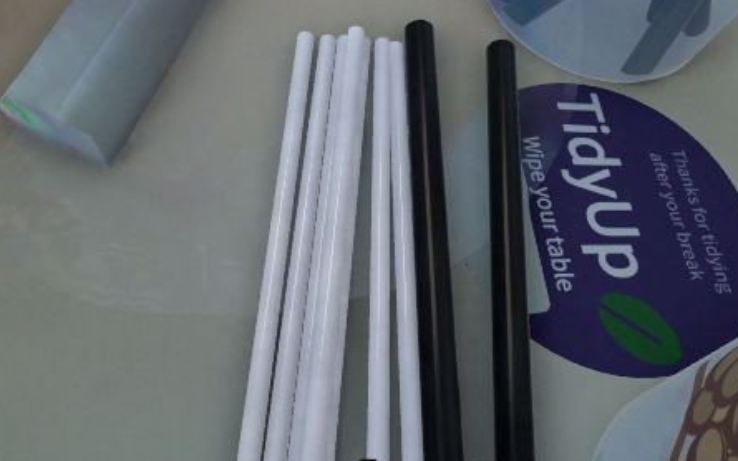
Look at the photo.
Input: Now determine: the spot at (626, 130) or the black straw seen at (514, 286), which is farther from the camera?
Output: The spot at (626, 130)
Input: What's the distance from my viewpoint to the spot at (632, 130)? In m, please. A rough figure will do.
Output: 0.25 m
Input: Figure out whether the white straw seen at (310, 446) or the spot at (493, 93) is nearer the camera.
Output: The white straw seen at (310, 446)
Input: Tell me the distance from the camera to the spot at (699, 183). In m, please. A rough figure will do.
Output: 0.24 m
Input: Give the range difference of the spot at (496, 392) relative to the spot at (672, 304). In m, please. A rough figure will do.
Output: -0.03 m
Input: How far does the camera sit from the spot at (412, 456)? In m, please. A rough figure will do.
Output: 0.17 m
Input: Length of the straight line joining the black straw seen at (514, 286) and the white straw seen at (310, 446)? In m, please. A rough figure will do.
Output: 0.08 m
